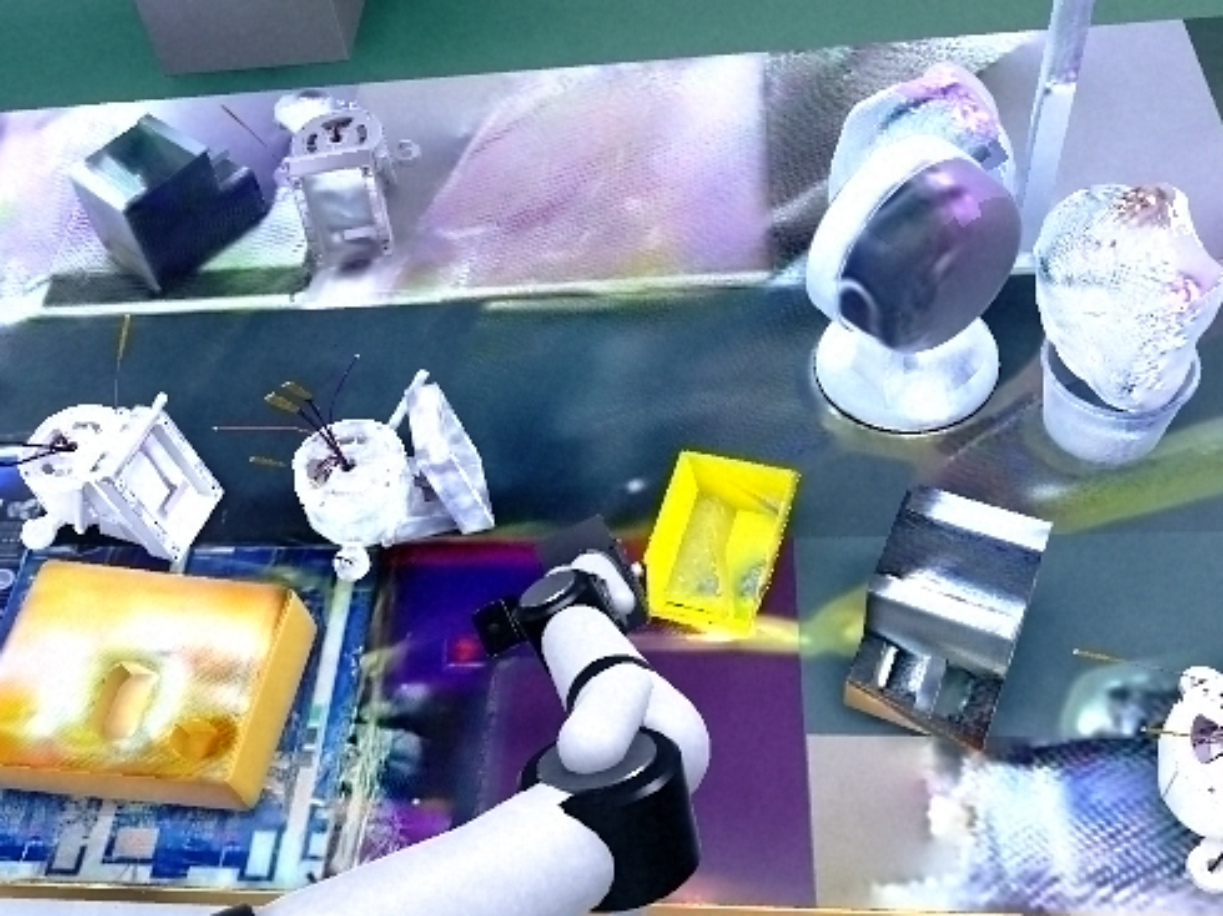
Query: I'd like to know which is nearer the camera: the white housing at pixel (340, 512) or the metallic block at pixel (922, 622).
Result: metallic block
Query: how wide the metallic block at pixel (922, 622) is? Use m. Leave out the unit.
Result: 0.13
Query: Does the white stand fan at pixel (932, 355) stretch wider than 0.3m? Yes or no?
Result: no
Query: The metallic block at pixel (922, 622), length end to end? Use m. Leave out the unit.
Result: 0.21
Query: Before the grasp: does the yellow parts bin at pixel (755, 495) fit within a 0.07m grip aperture? Yes or no?
Result: no
Query: Find the distance between the white stand fan at pixel (932, 355) and the camera. Use m. Leave out the unit.
Result: 1.40
Query: Between the orange foam block at pixel (210, 677) and the white stand fan at pixel (932, 355), how far is it? Use m. Leave out the unit.
Result: 0.81
